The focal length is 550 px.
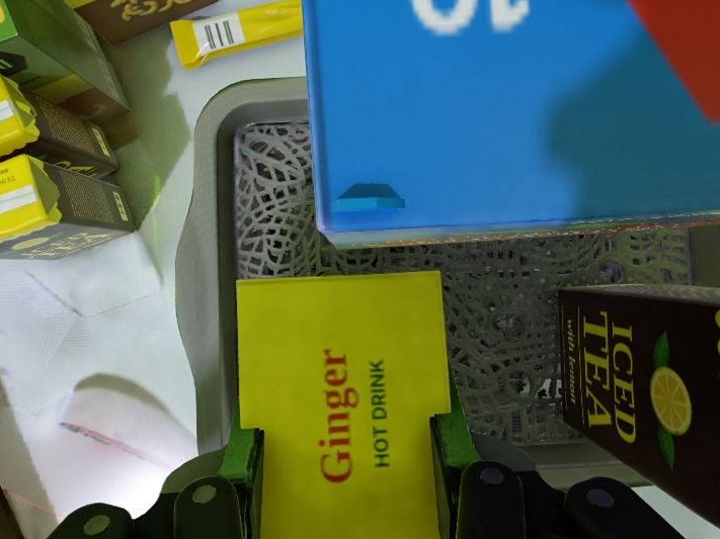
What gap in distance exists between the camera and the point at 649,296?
0.609ft

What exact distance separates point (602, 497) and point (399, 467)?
44 millimetres

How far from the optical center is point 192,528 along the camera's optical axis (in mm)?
103

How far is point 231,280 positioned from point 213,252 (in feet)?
0.060

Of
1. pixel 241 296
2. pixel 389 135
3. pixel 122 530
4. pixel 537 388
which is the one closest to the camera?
pixel 389 135

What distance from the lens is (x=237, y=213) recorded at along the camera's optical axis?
0.839ft

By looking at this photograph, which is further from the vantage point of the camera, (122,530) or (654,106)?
(122,530)

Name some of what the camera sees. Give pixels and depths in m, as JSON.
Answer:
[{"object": "small yellow box", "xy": [382, 370], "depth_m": 0.132}, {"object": "yellow wrapped wafer", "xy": [273, 16], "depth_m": 0.392}, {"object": "gray container", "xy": [203, 263], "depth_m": 0.242}]

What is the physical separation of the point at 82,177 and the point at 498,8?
350 millimetres

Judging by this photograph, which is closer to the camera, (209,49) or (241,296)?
(241,296)

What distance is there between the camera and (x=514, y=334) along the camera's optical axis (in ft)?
0.971

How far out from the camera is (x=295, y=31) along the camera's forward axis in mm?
405

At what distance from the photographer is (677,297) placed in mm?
173

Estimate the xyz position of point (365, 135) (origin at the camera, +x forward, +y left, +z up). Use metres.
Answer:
(0.057, -0.001, 0.014)

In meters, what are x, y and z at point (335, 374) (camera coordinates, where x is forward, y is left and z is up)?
(0.131, 0.006, -0.024)

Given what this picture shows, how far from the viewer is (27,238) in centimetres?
31.2

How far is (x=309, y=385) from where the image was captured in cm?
13.1

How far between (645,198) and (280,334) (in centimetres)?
9.0
